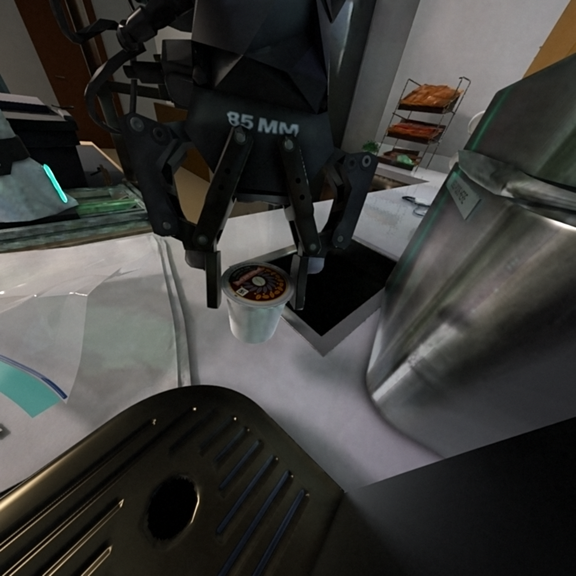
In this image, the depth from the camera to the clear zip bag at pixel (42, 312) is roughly 0.14 meters.
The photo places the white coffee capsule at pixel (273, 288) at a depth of 0.14 meters.
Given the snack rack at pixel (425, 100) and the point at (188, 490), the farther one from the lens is the snack rack at pixel (425, 100).
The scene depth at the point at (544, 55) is 0.29 meters.
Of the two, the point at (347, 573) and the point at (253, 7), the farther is the point at (253, 7).
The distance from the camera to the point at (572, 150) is 0.07 meters.
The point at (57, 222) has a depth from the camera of 0.47 meters.
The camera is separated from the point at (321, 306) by 0.53 meters.
